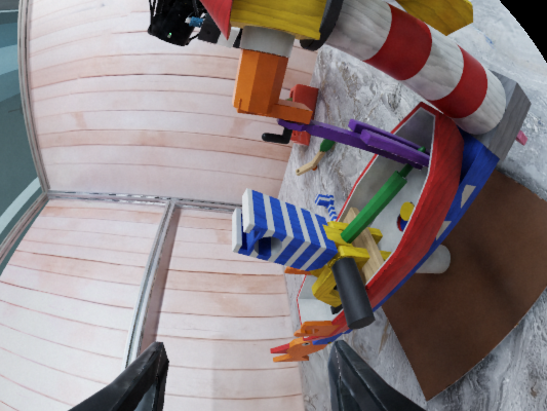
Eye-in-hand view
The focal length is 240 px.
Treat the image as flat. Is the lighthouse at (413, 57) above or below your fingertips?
Above.
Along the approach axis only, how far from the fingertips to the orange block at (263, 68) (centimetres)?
2.7 centimetres.
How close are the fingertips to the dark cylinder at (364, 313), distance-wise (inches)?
2.4 inches.
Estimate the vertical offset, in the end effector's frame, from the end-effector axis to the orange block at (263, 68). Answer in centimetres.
10.7 centimetres up.
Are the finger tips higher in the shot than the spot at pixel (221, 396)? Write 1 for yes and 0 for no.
1.
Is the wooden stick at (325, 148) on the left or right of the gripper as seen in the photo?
Right.
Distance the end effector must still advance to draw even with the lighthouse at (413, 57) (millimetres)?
19 millimetres.
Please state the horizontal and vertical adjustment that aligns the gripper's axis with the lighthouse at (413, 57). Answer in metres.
0.059 metres right and 0.120 metres up.
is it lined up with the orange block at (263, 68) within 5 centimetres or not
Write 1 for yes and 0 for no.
0
